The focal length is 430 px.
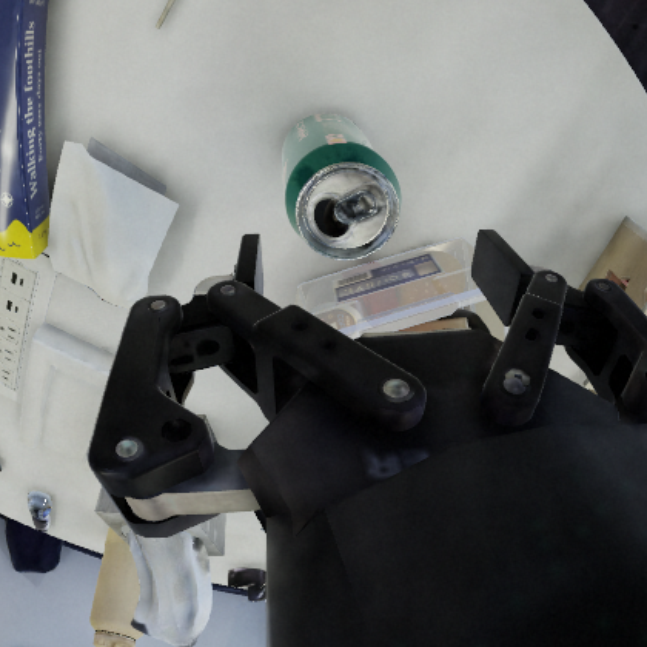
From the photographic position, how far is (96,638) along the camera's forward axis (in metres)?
0.481

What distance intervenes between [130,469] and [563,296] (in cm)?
11.8

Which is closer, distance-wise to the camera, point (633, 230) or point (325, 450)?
point (325, 450)

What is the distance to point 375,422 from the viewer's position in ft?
0.254

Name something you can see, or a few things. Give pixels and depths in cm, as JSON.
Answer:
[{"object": "green soda can", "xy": [347, 188], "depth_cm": 20.7}, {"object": "white tissue", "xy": [119, 207], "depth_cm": 27.8}]

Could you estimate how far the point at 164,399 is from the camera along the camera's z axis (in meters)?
0.080

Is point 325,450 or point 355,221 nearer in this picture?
point 325,450

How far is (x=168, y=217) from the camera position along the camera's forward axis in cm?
29.7

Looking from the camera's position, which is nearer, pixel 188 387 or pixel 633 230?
pixel 188 387

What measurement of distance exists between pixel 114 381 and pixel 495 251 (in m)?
0.129

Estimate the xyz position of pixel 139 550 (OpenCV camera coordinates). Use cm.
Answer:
(-19.0, 24.8, 38.8)

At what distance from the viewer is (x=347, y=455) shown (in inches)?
2.93

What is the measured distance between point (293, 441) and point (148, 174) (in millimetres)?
291

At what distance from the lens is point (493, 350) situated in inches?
3.85

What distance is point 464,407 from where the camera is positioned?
84mm

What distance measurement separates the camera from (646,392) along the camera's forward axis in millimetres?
81

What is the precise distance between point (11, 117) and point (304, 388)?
0.965 ft

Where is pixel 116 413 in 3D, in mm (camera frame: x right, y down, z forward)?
(-40, 18, 76)
